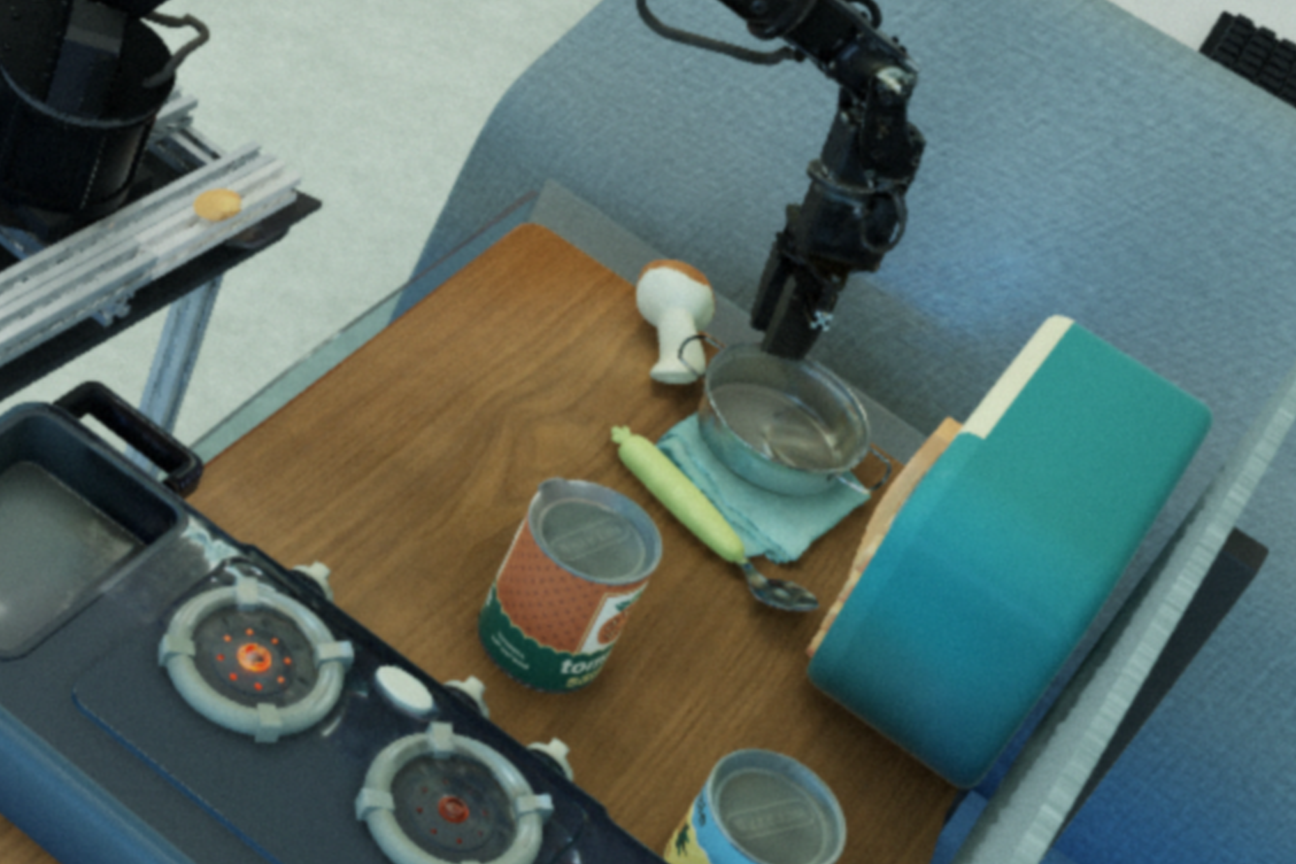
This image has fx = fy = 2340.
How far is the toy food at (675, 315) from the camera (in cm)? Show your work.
Physical size: about 7.3 cm
Opposite edges: (675, 259), (675, 383)
Apparent size = 383 - 259 = 124 px
Distance from the camera = focal length * physical size / apparent size = 2340 * 7.3 / 124 = 137.8 cm
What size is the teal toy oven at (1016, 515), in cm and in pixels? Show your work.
Physical size: about 23.8 cm
Opposite edges: (875, 727), (1124, 354)
Apparent size = sqrt((1124 - 875)^2 + (727 - 354)^2) = 448 px
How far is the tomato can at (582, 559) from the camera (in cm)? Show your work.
Physical size: about 10.4 cm
Opposite edges: (524, 684), (615, 489)
Apparent size = sqrt((615 - 524)^2 + (684 - 489)^2) = 215 px
Distance from the camera = focal length * physical size / apparent size = 2340 * 10.4 / 215 = 113.2 cm
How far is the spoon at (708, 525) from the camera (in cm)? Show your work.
Physical size: about 14.3 cm
Opposite edges: (611, 432), (799, 611)
Apparent size = sqrt((799 - 611)^2 + (611 - 432)^2) = 260 px
Distance from the camera = focal length * physical size / apparent size = 2340 * 14.3 / 260 = 128.7 cm
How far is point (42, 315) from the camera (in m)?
1.231
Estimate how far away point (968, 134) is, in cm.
147.7
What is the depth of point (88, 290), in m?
1.257
